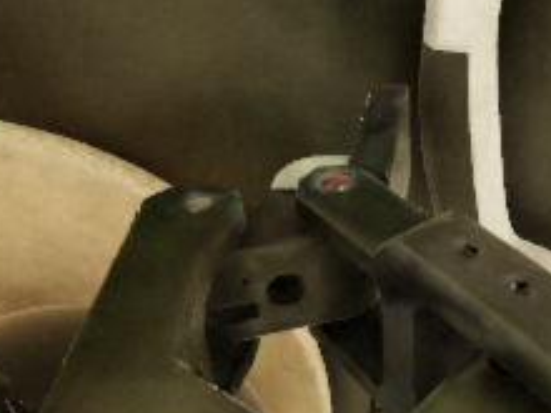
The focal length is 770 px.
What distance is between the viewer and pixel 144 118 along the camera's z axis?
0.655 feet

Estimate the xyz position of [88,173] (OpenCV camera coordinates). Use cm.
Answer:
(-4.2, -0.9, 20.0)

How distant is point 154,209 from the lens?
0.116 m

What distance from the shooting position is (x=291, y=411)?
0.755ft

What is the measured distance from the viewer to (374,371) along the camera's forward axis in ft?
0.377

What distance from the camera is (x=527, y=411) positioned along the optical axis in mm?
78

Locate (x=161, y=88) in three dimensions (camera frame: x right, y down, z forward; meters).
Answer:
(-0.026, -0.028, 0.194)

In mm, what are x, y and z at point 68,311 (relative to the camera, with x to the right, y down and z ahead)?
(-44, 22, 197)

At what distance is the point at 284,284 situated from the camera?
0.395ft

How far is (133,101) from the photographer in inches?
7.78

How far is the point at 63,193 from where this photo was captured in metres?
0.204

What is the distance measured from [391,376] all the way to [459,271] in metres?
0.025

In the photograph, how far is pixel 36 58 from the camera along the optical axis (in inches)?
7.75

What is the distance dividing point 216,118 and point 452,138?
0.196 feet
